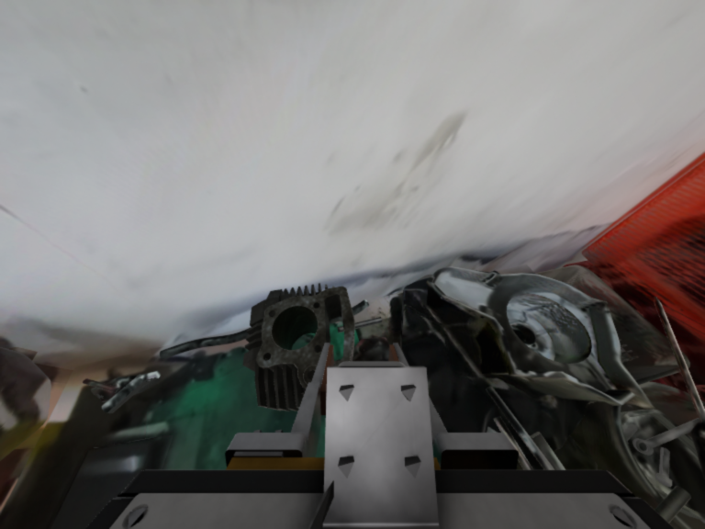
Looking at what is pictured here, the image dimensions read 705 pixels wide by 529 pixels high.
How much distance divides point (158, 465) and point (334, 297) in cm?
27.6

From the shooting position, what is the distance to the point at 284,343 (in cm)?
29.3

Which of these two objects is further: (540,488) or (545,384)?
(545,384)

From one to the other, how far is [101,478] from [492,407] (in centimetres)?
43.1

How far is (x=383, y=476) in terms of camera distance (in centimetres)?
5.1

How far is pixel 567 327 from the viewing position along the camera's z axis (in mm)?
263

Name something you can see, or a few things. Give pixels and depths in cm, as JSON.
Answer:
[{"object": "grey ring spanner", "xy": [681, 429], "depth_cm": 23.5}, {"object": "black curved tube", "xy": [178, 349], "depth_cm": 32.1}, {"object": "silver engine side cover", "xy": [553, 330], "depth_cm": 27.9}, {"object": "dark finned cylinder block", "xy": [274, 365], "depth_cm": 22.8}]

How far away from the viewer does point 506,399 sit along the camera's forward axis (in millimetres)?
245

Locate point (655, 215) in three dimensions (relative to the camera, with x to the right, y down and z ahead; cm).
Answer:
(49.1, -8.0, 34.1)

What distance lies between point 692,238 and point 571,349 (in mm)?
284

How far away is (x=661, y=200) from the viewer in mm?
333

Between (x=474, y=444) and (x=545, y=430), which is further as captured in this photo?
(x=545, y=430)

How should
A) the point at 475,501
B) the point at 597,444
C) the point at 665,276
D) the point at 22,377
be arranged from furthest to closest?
the point at 665,276, the point at 597,444, the point at 22,377, the point at 475,501

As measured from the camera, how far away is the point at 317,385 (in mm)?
108

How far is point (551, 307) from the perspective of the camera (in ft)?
0.901

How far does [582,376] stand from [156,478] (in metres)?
0.332

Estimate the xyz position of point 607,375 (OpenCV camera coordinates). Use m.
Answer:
(0.262, 0.114, 0.217)

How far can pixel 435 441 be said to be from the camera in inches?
3.03
